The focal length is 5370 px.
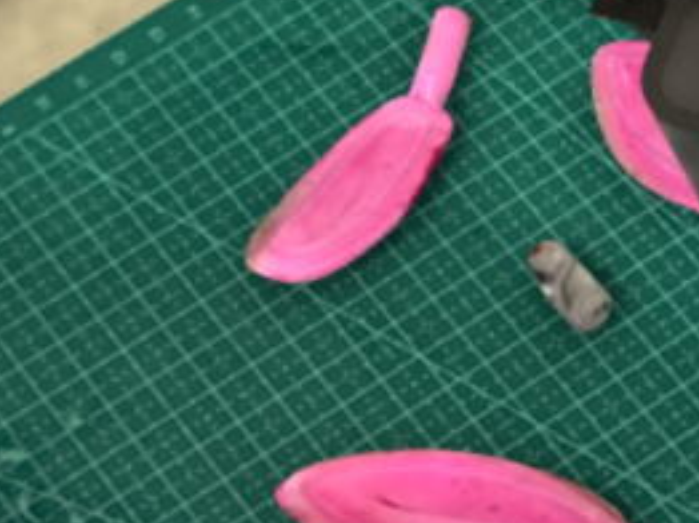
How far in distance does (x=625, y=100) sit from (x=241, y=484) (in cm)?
12.1

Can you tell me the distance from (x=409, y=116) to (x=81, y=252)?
0.08 m

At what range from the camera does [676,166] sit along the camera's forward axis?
1.16 meters

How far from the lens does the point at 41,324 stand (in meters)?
1.16

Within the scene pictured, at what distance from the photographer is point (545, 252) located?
45.01 inches

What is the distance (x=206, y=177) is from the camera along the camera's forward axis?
3.853 feet

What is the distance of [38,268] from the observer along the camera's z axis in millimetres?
1167

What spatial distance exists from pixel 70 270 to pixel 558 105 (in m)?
0.11

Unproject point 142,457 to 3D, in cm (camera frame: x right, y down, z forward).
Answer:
(-4.4, 4.2, 113.9)

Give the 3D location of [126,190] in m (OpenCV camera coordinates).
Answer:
(-0.049, -0.015, 1.175)

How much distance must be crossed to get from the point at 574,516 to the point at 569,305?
0.05 meters

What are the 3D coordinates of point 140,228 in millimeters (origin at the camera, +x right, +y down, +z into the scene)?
(-46, -7, 1169)

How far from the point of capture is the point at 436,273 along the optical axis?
1155 millimetres

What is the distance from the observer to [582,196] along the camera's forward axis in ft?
3.81

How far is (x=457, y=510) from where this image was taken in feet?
3.67

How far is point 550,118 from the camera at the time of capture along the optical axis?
117.3 cm
